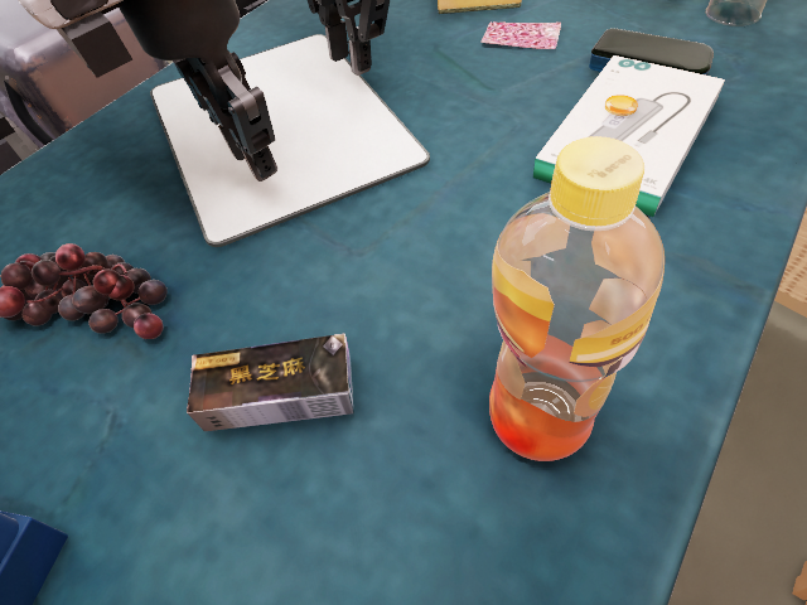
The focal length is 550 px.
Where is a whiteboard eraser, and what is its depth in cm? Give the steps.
Position in the image: (657, 49)
Edges: (591, 49), (713, 54)
Span in pixels = √((713 - 591)² + (54 - 49)²) = 122 px
True span ≈ 12.1 cm
Distance = focal length · true span / span in pixels = 550 · 12.1 / 122 = 54.5 cm
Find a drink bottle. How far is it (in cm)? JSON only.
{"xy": [561, 266], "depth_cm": 20.6}
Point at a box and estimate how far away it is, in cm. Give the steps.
Position in the image: (227, 391)
Edges: (189, 392), (351, 373)
Span in pixels = √((351 - 189)² + (392 - 373)²) = 163 px
True span ≈ 10.8 cm
Distance = focal length · true span / span in pixels = 550 · 10.8 / 163 = 36.4 cm
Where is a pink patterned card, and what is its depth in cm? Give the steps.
Position in the image: (542, 38)
Edges: (484, 35), (558, 35)
Span in pixels = 558 - 484 = 74 px
True span ≈ 8.8 cm
Distance = focal length · true span / span in pixels = 550 · 8.8 / 74 = 65.4 cm
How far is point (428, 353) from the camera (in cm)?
40.4
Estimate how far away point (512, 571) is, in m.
0.312
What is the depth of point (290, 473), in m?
0.358
